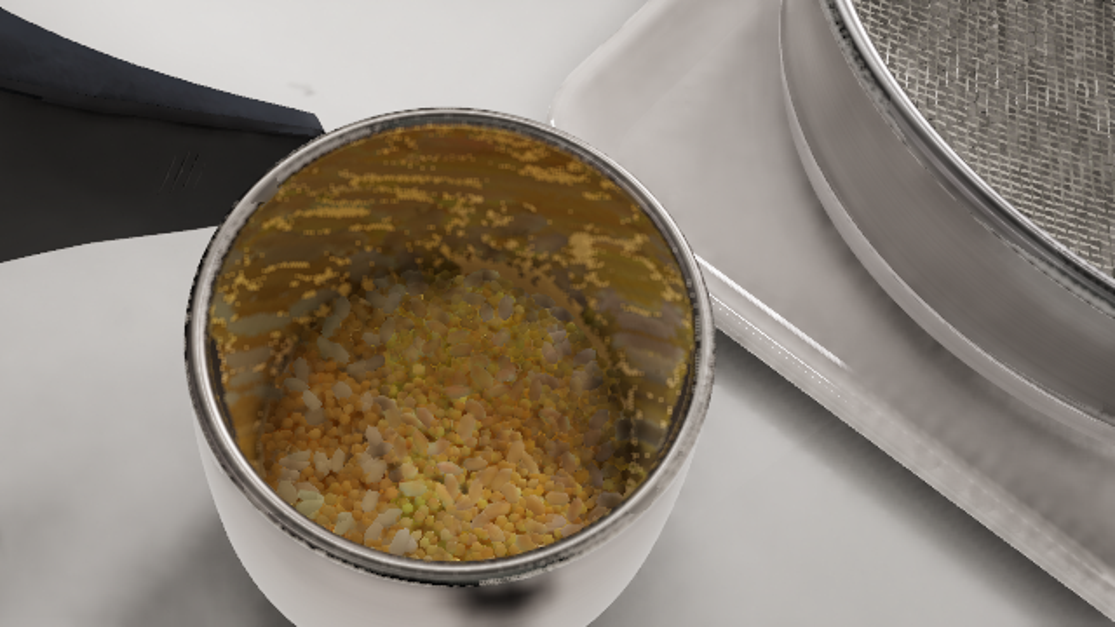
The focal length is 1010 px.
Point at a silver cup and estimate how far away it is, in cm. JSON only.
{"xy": [424, 182], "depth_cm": 15.6}
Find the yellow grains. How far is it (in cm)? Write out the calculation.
Position in the image: (448, 441)
Opposite edges: (397, 393), (499, 470)
Size in pixels = √((499 − 397)² + (470 − 393)²) = 128 px
Real size ≈ 2.1 cm
Distance from the camera = focal length × real size / size in pixels = 1010 × 2.1 / 128 = 16.6 cm
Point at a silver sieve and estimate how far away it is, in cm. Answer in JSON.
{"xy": [1067, 345], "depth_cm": 18.9}
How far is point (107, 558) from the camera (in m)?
0.18
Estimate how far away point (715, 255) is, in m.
0.23
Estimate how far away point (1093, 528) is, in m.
0.21
